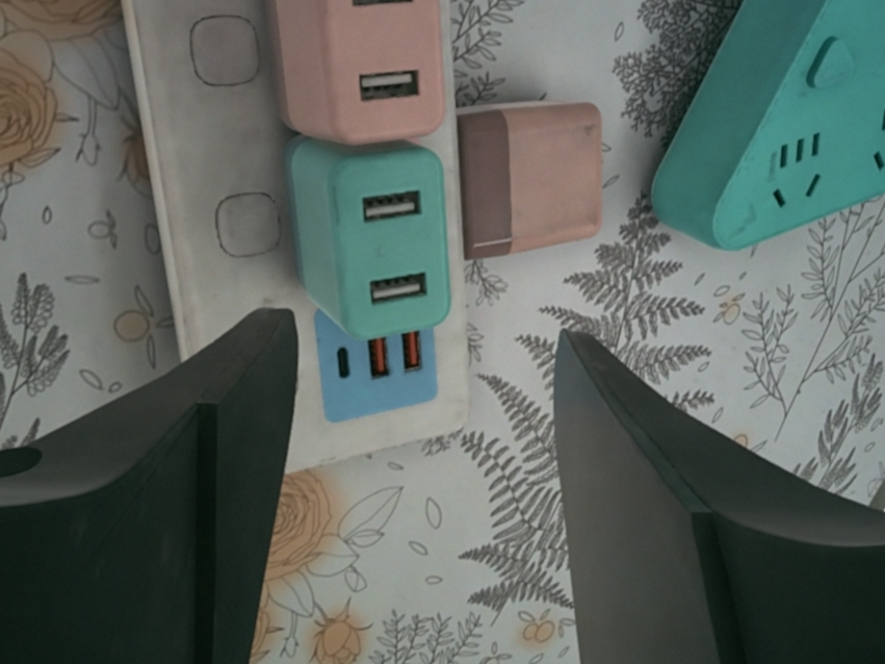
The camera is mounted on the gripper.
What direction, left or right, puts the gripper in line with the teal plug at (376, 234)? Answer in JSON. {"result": "left"}
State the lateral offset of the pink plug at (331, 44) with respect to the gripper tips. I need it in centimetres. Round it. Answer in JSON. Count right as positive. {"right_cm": -2}
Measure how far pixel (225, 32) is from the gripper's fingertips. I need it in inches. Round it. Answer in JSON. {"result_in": 4}
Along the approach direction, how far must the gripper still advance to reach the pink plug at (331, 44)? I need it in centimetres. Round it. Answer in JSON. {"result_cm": 6}
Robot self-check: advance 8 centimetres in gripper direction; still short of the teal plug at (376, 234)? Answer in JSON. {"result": false}
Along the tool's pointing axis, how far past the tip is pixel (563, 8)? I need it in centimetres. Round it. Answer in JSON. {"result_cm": 15}
